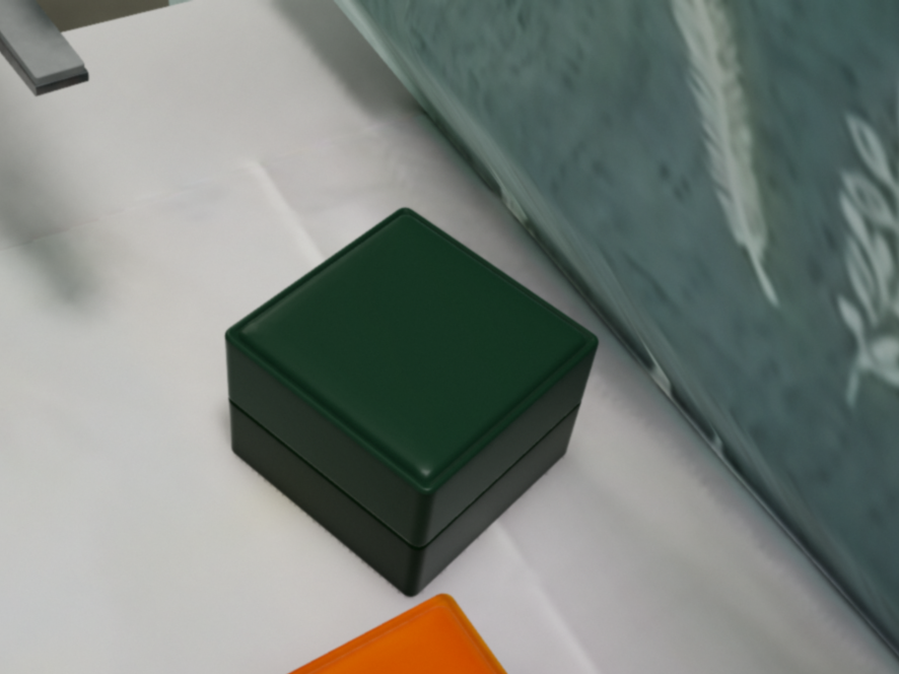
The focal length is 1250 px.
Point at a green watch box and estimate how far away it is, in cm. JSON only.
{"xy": [418, 464], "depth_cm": 43.4}
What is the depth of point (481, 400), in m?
0.453
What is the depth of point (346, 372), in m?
0.455
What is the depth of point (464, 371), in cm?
46.1
